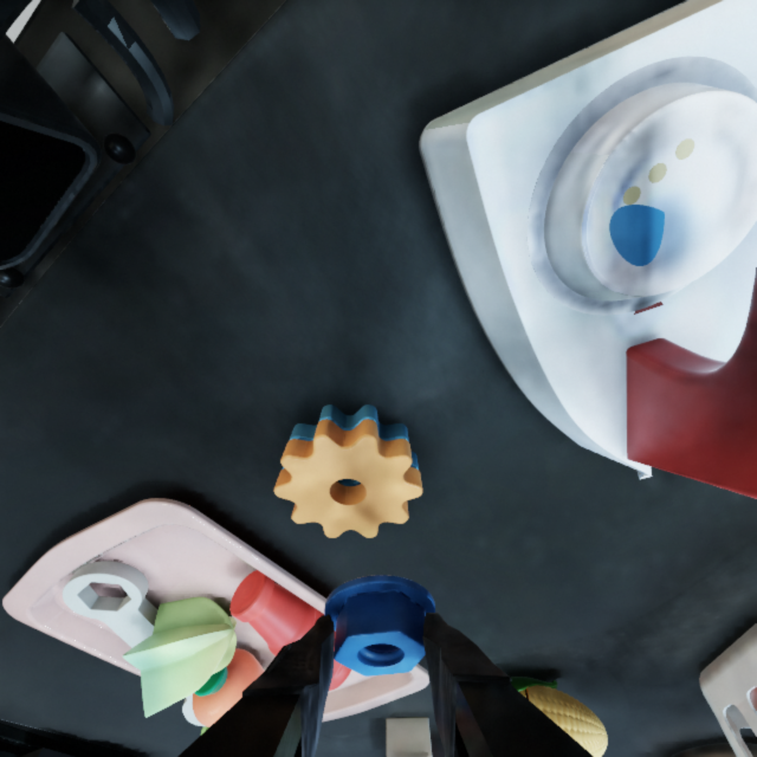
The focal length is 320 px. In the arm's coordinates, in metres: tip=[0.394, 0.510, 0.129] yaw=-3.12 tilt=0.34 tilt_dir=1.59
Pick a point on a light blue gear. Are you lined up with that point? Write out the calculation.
Light blue gear: pixel (332, 412)
Where the gripper would land: (378, 522)
Offset right in the picture: about -0.016 m
Offset up in the picture: about 0.041 m
Picture right, in the arm's axes = (cos(yaw), sin(yaw)) = (cos(-3.12), sin(-3.12)) = (-1.000, -0.022)
Picture up, in the arm's axes = (-sin(yaw), cos(yaw)) = (0.022, -1.000)
Move = offset right * picture right + offset up * picture up = -0.016 * (-1.000, -0.022) + 0.041 * (0.022, -1.000) = (0.017, -0.041) m
Target = tip + move = (0.394, 0.510) + (0.017, -0.041) = (0.411, 0.469) m
Length of the move = sqrt(0.017^2 + (-0.041)^2) = 0.044 m
Lined up (within 0.02 m)? 0.044 >= 0.02, so no
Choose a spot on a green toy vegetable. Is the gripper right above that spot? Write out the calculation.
Green toy vegetable: pixel (186, 665)
Where the gripper would land: (378, 522)
Offset right in the picture: about -0.095 m
Offset up in the picture: about -0.092 m
Picture right, in the arm's axes = (cos(yaw), sin(yaw)) = (cos(-3.12), sin(-3.12)) = (-1.000, -0.022)
Picture up, in the arm's axes = (-sin(yaw), cos(yaw)) = (0.022, -1.000)
Move = offset right * picture right + offset up * picture up = -0.095 * (-1.000, -0.022) + (-0.092) * (0.022, -1.000) = (0.093, 0.094) m
Target = tip + move = (0.394, 0.510) + (0.093, 0.094) = (0.487, 0.604) m
Length of the move = sqrt(0.093^2 + 0.094^2) = 0.132 m
Lined up (within 0.02 m)? 0.132 >= 0.02, so no
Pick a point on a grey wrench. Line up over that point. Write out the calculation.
Grey wrench: pixel (131, 628)
Where the gripper would land: (378, 522)
Offset right in the picture: about -0.133 m
Offset up in the picture: about -0.092 m
Picture right, in the arm's axes = (cos(yaw), sin(yaw)) = (cos(-3.12), sin(-3.12)) = (-1.000, -0.022)
Picture up, in the arm's axes = (-sin(yaw), cos(yaw)) = (0.022, -1.000)
Move = offset right * picture right + offset up * picture up = -0.133 * (-1.000, -0.022) + (-0.092) * (0.022, -1.000) = (0.131, 0.095) m
Target = tip + move = (0.394, 0.510) + (0.131, 0.095) = (0.525, 0.605) m
Length of the move = sqrt(0.131^2 + 0.095^2) = 0.162 m
Lined up before moving (within 0.02 m)? 0.162 >= 0.02, so no
